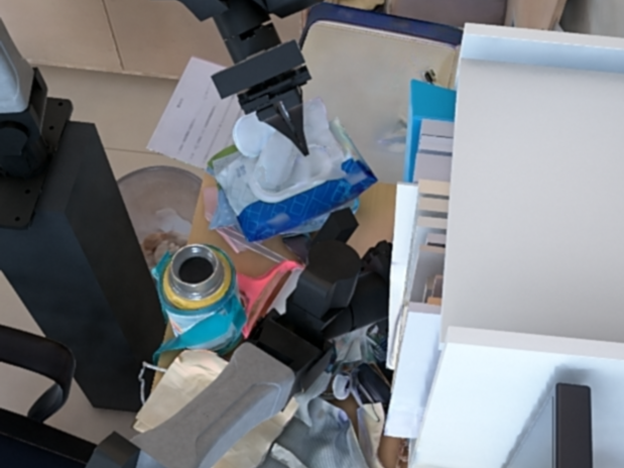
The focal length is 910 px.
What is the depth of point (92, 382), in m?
1.68
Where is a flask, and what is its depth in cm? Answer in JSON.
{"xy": [197, 301], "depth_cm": 99.5}
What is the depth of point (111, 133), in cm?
216.2
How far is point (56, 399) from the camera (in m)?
1.31
